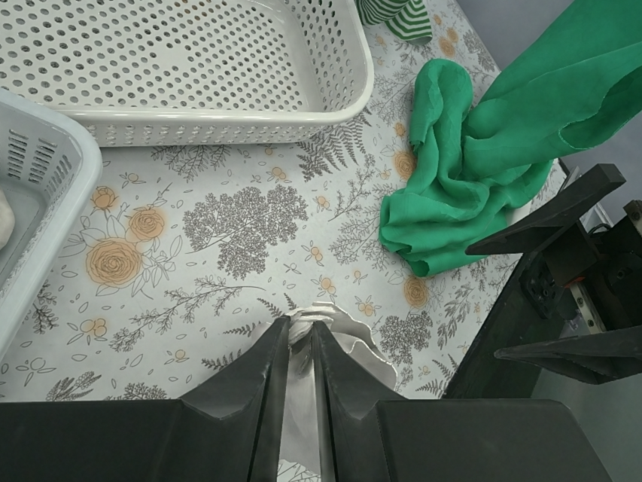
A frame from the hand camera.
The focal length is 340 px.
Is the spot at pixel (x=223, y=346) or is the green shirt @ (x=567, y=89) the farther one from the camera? the green shirt @ (x=567, y=89)
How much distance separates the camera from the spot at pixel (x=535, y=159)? 378 millimetres
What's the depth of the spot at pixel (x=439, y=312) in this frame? 436 millimetres
